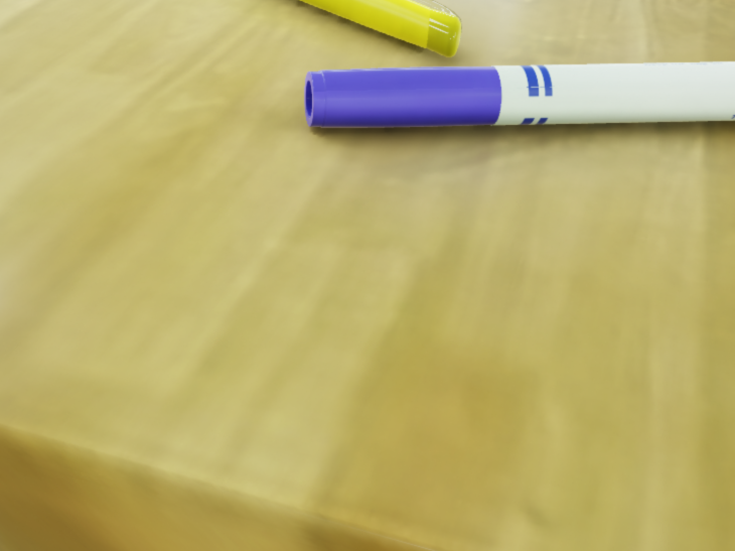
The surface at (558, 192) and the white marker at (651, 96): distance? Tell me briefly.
Straight line: 4.5 cm.
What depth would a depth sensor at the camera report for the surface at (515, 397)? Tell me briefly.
17.7 cm.
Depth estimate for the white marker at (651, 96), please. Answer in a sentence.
It's roughly 26.1 cm from the lens.
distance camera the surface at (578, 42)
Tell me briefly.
Roughly 31.5 cm.
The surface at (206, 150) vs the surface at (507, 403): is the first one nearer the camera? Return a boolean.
False
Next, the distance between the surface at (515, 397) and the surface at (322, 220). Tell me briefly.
Close to 6.2 cm.
